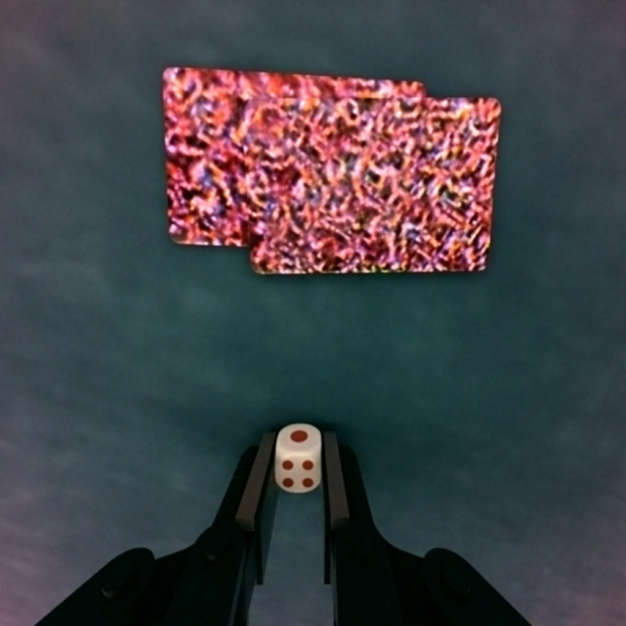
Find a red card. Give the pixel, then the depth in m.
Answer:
(189,112), 0.076 m

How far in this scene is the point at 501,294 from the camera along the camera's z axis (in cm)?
9.0

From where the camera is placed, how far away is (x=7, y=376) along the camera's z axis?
9.3 cm

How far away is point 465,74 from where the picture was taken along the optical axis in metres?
0.077

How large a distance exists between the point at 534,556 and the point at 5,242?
0.266m

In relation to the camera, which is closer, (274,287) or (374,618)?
(374,618)

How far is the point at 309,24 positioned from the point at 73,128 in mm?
88

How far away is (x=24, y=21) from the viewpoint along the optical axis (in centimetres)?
7.4

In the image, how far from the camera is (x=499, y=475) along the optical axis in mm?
103

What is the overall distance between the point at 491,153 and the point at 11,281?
0.183 meters

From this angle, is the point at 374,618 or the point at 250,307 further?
the point at 250,307

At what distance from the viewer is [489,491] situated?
104 millimetres

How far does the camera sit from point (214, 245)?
8.5cm

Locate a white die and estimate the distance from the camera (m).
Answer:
(298, 460), 0.080 m

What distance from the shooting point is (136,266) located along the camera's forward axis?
8.6cm

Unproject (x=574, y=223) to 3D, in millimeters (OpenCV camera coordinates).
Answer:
(99, -34, 86)

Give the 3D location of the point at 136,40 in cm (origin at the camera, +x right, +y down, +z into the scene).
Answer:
(-5.8, -9.0, 7.5)

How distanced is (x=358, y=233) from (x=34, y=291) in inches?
4.94

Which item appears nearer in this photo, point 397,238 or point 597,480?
point 397,238
